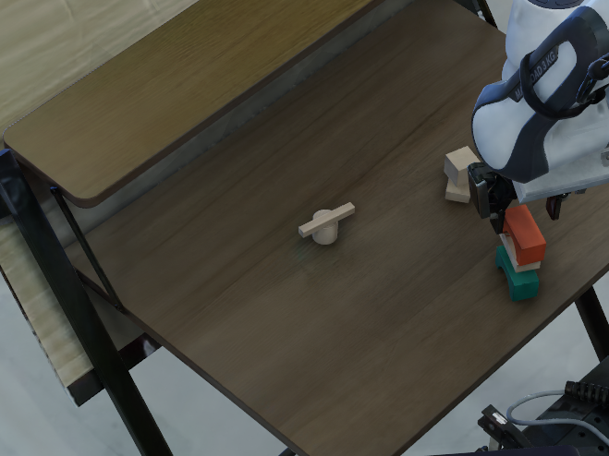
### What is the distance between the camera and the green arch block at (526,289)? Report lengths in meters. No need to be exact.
2.3 m

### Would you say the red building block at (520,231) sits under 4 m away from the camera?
yes

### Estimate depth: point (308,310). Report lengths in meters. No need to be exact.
2.3 m

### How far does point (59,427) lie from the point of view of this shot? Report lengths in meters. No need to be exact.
3.0 m

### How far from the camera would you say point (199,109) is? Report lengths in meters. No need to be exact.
2.3 m

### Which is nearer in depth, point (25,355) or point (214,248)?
point (214,248)

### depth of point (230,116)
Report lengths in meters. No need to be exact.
2.5 m

